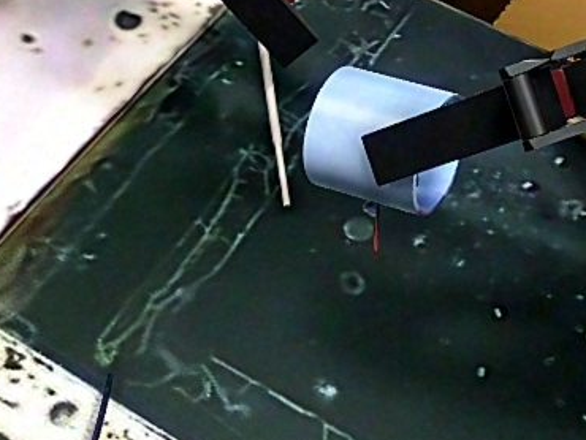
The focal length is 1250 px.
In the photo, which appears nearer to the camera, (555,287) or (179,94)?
(555,287)

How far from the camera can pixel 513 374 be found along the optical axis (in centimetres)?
70.3

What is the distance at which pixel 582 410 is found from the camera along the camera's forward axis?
0.69 m

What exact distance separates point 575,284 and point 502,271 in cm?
4.2

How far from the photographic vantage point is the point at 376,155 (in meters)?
0.54

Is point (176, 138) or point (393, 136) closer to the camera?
point (393, 136)

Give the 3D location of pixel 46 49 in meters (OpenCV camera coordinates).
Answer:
(-0.161, -0.111, 0.812)

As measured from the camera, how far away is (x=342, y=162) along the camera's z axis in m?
0.56

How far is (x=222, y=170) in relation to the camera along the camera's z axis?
774 millimetres

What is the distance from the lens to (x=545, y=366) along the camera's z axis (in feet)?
2.32

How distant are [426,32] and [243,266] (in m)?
0.21

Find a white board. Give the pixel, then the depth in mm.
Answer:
[3,124], 778 mm

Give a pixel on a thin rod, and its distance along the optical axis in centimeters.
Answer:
(281, 171), 76.7 centimeters

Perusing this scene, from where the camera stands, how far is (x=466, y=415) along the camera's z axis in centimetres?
68.9

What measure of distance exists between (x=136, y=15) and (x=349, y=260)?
0.23m

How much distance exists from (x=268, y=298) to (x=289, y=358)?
0.04m

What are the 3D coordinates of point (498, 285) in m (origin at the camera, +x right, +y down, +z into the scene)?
(0.118, 0.038, 0.734)

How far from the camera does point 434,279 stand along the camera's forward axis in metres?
0.73

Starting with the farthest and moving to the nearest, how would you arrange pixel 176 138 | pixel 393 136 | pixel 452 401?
1. pixel 176 138
2. pixel 452 401
3. pixel 393 136
